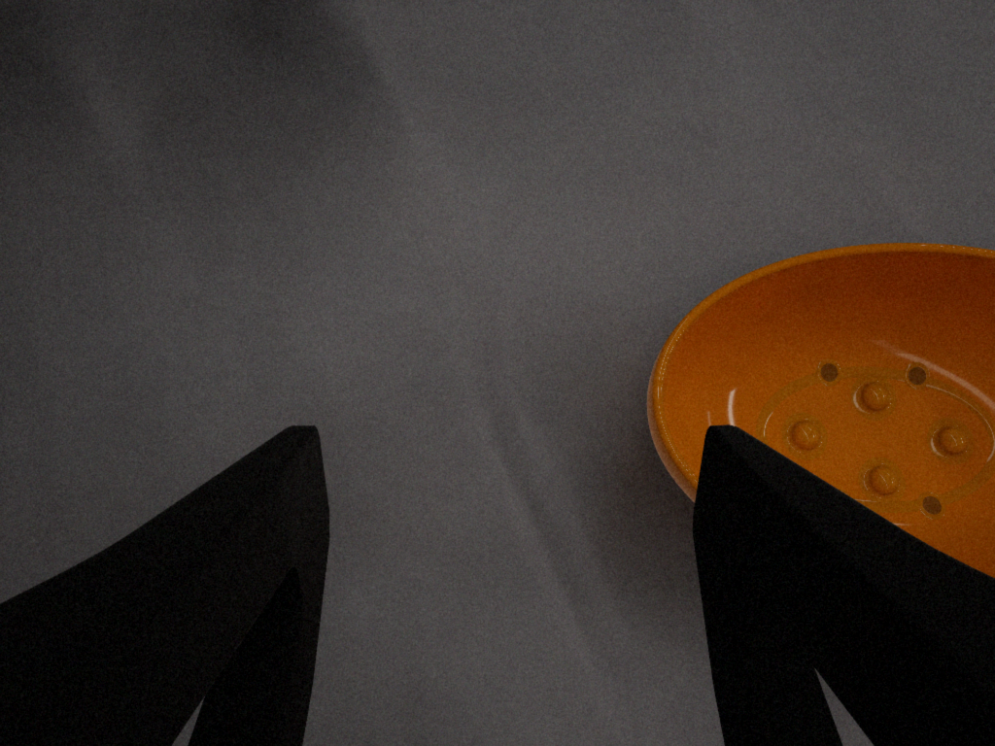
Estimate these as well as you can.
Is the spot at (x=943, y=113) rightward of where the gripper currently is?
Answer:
yes
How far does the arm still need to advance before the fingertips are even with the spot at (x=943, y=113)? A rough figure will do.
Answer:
Roughly 20 centimeters.
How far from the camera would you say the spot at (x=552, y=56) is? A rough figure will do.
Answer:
27 centimeters, roughly.
